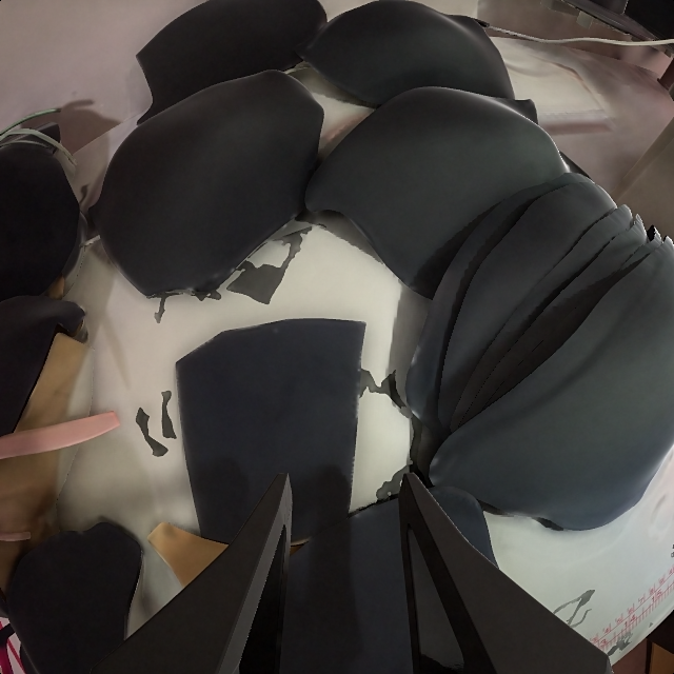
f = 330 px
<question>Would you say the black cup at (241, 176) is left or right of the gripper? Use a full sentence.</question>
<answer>To grasp the black cup at (241, 176), the jaws have to slide left.</answer>
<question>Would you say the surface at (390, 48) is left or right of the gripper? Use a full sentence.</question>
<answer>To grasp the surface at (390, 48), the jaws have to slide right.</answer>
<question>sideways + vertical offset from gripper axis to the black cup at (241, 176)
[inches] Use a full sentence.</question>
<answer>Aligning the claw with the black cup at (241, 176) in the gripper frame takes 1.8 inches to the left and 3.4 inches up.</answer>
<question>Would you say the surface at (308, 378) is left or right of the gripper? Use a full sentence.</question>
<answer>To grasp the surface at (308, 378), the jaws have to slide left.</answer>
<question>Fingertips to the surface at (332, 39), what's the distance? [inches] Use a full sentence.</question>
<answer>The gap from the gripper tips to the surface at (332, 39) is around 10.4 inches.</answer>
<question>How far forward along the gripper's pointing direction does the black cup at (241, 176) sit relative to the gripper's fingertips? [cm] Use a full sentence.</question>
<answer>The along-axis distance from the fingertips to the black cup at (241, 176) works out to 9.1 centimeters.</answer>
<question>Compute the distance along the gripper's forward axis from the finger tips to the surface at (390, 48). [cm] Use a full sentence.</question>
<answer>Depth-wise, along the approach, the surface at (390, 48) lies in front of the fingers by 16.6 centimeters.</answer>
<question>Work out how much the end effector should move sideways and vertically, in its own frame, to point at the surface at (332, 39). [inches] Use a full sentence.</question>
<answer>The in-plane displacement from the gripper axis to the surface at (332, 39) amounts to 0.2 inches to the left and 7.5 inches up.</answer>
